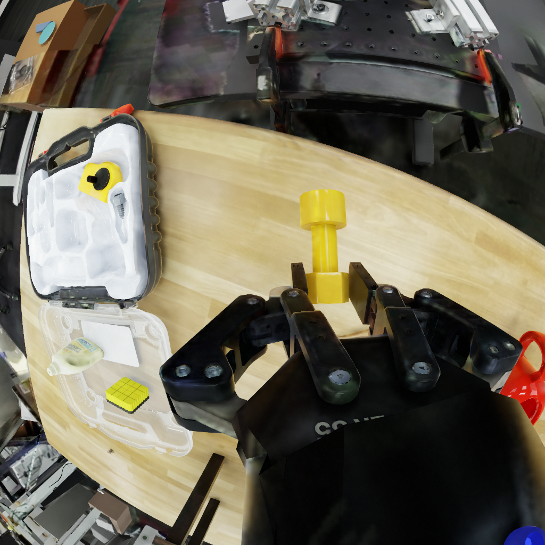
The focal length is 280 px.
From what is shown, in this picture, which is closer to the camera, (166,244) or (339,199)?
(339,199)

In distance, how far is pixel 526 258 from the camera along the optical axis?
0.238 m

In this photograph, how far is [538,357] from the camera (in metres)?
0.251

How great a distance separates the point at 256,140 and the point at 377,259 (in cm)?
18.2

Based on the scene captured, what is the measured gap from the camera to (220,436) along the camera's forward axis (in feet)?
1.218

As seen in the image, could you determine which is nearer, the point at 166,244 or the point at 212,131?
the point at 212,131

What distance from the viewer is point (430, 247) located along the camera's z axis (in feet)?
0.870

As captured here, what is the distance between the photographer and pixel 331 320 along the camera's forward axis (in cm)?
30.3

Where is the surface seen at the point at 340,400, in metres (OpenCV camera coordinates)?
(0.018, 0.034, 0.067)

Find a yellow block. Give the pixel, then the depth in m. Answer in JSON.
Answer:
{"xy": [129, 392], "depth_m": 0.346}

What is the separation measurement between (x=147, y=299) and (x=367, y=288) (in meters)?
0.306

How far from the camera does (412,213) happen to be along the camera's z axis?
263 mm

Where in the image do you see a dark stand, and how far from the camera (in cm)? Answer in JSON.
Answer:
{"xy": [181, 534], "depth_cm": 22.6}

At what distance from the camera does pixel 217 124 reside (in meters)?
0.287

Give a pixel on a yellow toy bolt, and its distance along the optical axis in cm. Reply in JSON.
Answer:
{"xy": [325, 279], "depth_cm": 15.4}

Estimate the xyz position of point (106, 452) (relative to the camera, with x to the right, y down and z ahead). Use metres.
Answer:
(-0.379, 0.411, 0.466)

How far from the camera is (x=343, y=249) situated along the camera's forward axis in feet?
0.938

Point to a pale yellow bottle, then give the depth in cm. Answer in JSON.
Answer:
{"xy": [69, 356], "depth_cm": 32.6}

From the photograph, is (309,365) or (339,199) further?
(339,199)

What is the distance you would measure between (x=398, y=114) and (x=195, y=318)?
87.2 centimetres

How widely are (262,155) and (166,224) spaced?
0.467ft
